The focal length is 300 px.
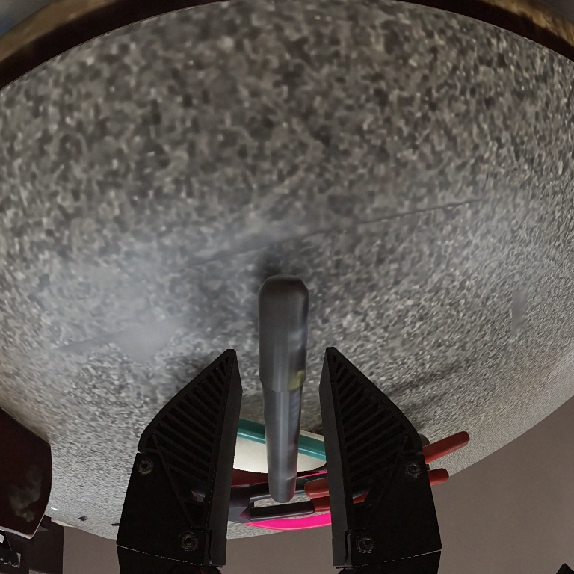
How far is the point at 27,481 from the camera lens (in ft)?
0.38

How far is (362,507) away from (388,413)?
31mm

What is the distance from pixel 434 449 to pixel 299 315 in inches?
5.80

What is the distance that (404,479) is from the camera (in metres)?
0.06

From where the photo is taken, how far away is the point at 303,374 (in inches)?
4.39

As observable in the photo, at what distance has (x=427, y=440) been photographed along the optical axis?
0.23m

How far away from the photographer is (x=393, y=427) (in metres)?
0.08

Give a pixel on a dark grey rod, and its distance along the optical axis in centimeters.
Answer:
(281,381), 10.8 centimeters

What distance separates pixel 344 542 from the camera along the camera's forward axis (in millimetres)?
54

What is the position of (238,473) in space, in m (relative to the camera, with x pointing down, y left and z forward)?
(0.115, 0.030, 0.158)

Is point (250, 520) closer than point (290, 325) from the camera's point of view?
No

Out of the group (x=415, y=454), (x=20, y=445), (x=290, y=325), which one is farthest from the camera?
(x=20, y=445)

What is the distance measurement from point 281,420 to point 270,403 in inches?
0.40

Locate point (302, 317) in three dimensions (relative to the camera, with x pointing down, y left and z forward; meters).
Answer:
(0.010, -0.005, 0.101)

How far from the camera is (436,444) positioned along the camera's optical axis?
0.16m

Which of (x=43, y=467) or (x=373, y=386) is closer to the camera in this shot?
(x=373, y=386)

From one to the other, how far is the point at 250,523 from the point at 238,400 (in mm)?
163

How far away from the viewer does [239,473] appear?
0.519ft
